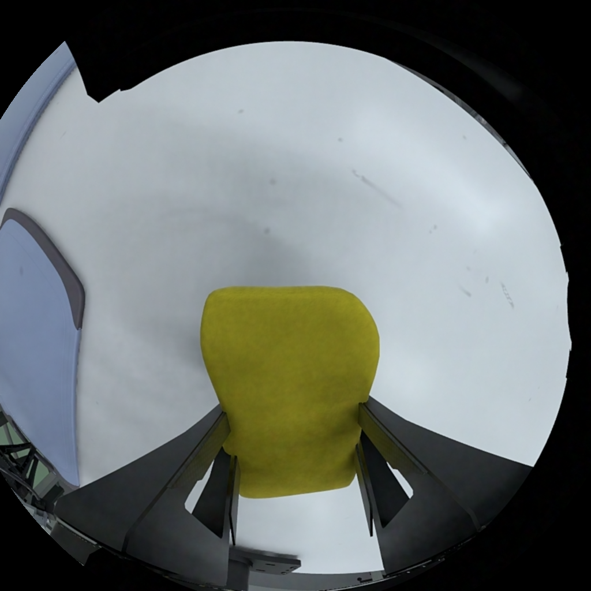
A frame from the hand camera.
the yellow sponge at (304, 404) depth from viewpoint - 3.1 inches
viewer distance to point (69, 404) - 5.7 inches
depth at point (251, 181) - 5.6 inches
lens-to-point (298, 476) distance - 3.1 inches
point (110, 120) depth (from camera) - 4.9 inches
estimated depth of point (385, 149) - 5.6 inches
